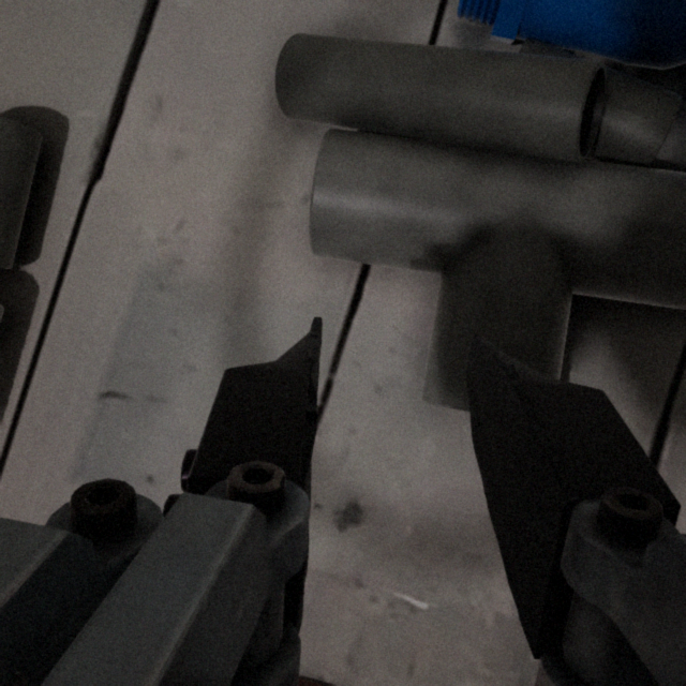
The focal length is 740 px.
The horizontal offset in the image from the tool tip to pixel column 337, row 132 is 1.1 cm left.
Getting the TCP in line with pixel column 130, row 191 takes 7.0 cm left and 1.1 cm up.
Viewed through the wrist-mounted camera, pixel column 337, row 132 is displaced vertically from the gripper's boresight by 3.0 cm up.
